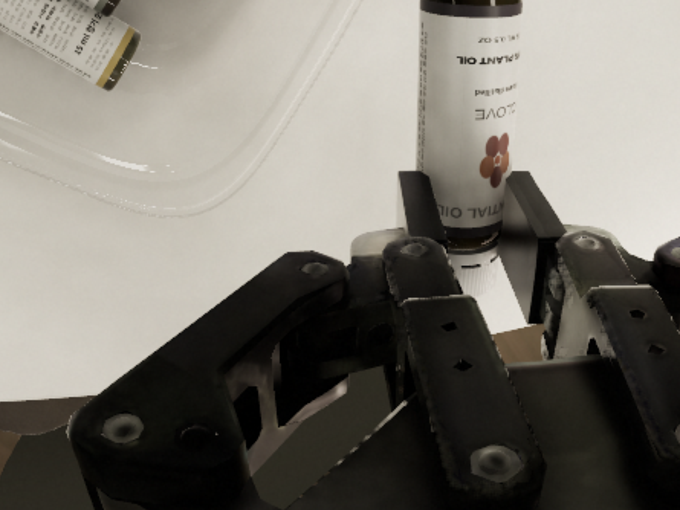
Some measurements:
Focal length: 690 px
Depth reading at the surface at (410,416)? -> 93 millimetres.
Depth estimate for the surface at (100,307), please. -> 299 millimetres.
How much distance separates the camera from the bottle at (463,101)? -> 148 millimetres.
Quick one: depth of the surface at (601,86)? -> 278 millimetres.
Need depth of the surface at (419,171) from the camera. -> 163 millimetres.
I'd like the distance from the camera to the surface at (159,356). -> 99 millimetres.
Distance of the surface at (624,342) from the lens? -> 92 millimetres.
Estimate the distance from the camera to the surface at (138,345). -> 314 millimetres.
